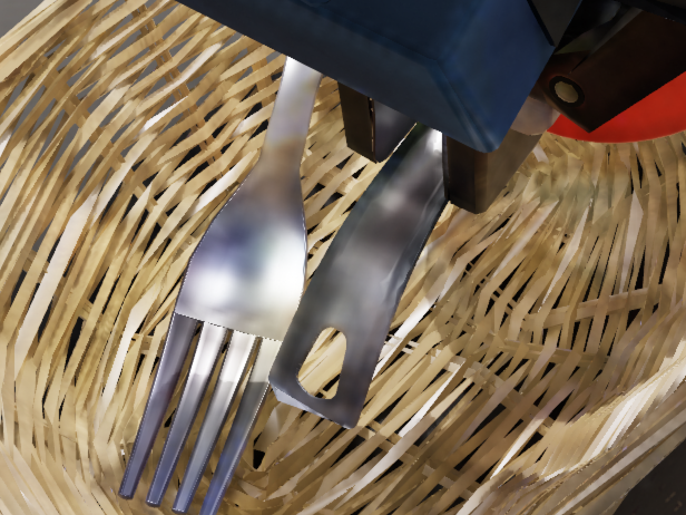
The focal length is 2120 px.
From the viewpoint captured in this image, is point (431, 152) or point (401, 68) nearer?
point (401, 68)

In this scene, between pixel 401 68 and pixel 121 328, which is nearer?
pixel 401 68

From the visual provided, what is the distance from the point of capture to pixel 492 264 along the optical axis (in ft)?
1.49

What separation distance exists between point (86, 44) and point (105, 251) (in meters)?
0.04

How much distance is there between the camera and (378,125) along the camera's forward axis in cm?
36.1

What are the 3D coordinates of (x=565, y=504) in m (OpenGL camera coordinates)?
(0.038, -0.043, -0.367)

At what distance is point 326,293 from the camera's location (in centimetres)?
37.2

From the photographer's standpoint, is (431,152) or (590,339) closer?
(431,152)

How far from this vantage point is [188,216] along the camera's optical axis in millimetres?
466

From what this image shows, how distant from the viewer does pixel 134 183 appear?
1.486ft

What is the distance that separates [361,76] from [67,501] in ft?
0.85

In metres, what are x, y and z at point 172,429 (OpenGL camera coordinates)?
(-0.035, -0.035, -0.432)

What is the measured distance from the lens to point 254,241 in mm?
447

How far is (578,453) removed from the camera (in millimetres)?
411

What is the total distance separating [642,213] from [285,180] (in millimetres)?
78

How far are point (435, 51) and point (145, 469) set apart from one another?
28.7 cm

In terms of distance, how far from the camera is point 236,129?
471mm
